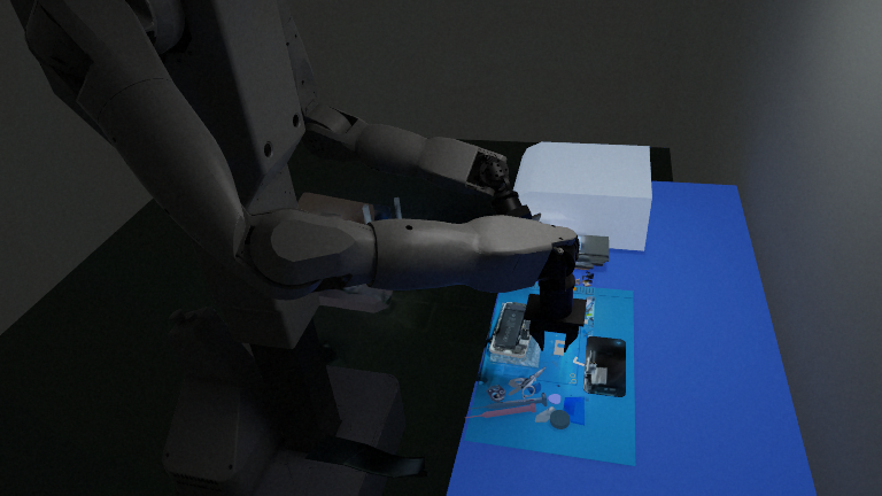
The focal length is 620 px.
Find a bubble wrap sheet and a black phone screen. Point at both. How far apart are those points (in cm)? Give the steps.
Bubble wrap sheet: pixel (534, 358), depth ≈ 118.6 cm
Black phone screen: pixel (606, 363), depth ≈ 116.2 cm
Difference in the image plane ≈ 13.3 cm
Depth difference = 118.6 - 116.2 = 2.4 cm
Distance = √(difference in the image plane² + depth difference²) = √(13.3² + 2.4²) = 13.5 cm
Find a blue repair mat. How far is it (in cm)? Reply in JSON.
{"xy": [613, 446], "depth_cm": 102.2}
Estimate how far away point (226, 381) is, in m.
1.604
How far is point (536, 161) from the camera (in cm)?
149.7
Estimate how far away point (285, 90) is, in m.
1.143
